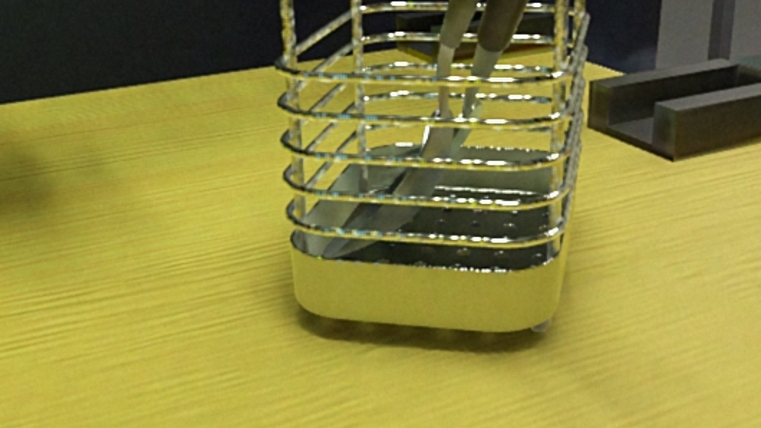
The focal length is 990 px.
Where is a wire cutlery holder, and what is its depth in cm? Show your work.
Position in the image: (467, 266)
Opposite edges: (288, 115), (582, 119)
Apparent size = √((582 − 288)² + (119 − 115)²) = 294 px
True size ≈ 8.0 cm
Depth = focal length × true size / apparent size = 990 × 8.0 / 294 = 26.9 cm
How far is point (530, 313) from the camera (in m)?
0.255
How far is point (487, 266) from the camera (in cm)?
28.7
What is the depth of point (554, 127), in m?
0.245
